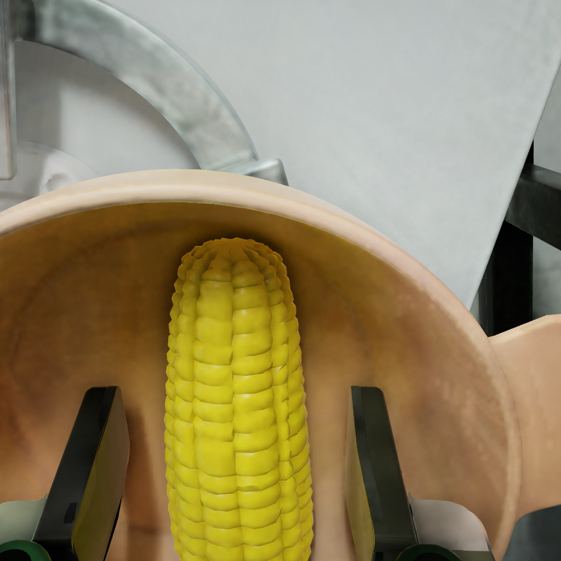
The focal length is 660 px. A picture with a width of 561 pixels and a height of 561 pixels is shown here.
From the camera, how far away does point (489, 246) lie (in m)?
0.185

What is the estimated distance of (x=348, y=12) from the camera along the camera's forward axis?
0.528 feet

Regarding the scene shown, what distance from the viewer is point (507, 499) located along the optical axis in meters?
0.118

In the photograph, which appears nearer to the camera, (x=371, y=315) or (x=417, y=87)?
(x=371, y=315)

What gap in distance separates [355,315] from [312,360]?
1.5cm

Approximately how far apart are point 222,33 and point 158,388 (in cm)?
8.6

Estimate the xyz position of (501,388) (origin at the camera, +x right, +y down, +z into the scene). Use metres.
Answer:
(0.036, 0.018, 0.108)

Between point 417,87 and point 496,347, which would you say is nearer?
point 496,347

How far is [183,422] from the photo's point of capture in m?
0.130

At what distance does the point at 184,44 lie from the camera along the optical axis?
0.160 metres

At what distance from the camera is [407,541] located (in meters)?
0.106

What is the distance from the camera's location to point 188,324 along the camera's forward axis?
12.5 centimetres

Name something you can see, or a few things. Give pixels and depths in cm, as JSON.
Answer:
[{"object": "yellow corn", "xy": [243, 305], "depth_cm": 12.2}]

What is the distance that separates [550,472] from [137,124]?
4.78 inches

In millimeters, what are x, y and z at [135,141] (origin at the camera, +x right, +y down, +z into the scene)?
(-37, -35, 167)

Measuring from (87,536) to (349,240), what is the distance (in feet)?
0.225

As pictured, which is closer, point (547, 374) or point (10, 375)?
point (547, 374)

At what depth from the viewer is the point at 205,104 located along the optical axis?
0.155m
